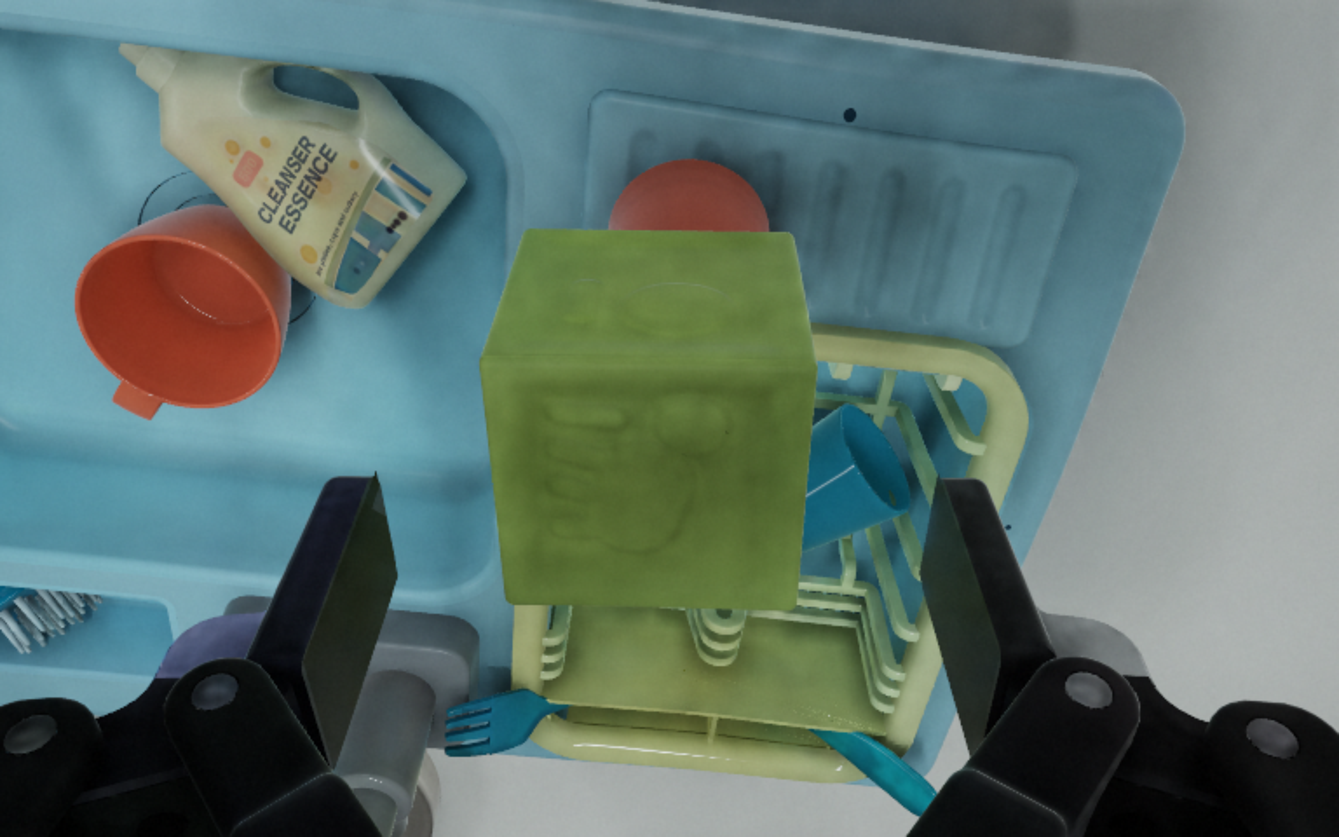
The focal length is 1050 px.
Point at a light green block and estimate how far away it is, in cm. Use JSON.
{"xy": [611, 457], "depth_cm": 17.4}
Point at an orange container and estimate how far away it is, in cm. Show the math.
Position in the image: (154, 285)
Edge pixels: (147, 221), (231, 404)
Span in pixels = √((231 - 147)² + (404 - 221)²) = 201 px
Actual span ≈ 5.9 cm
Distance from the camera = focal length · actual span / span in pixels = 1050 · 5.9 / 201 = 30.8 cm
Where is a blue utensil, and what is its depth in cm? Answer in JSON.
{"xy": [858, 754], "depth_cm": 36.4}
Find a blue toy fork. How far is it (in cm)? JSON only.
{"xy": [506, 728], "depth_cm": 35.2}
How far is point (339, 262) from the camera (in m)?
0.305
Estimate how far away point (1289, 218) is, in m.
0.368
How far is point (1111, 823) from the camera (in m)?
0.120
